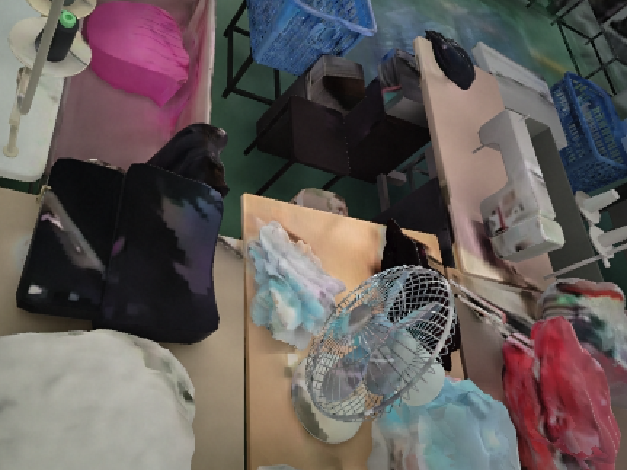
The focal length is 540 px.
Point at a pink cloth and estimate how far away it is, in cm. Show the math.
Position in the image: (138, 42)
Endpoints: (87, 27), (188, 69)
Span in the image = sqrt((188 - 87)^2 + (69 - 27)^2) = 109 px
Actual span: about 34.5 cm
Depth = focal length * actual span / span in the image = 540 * 34.5 / 109 = 170.9 cm
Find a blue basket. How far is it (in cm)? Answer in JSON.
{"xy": [287, 13], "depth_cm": 213.3}
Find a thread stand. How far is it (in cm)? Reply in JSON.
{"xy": [26, 29], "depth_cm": 103.5}
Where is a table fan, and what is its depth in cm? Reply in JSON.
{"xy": [342, 393], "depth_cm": 106.8}
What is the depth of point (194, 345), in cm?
125.5
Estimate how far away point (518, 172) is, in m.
1.932
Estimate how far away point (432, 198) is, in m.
2.163
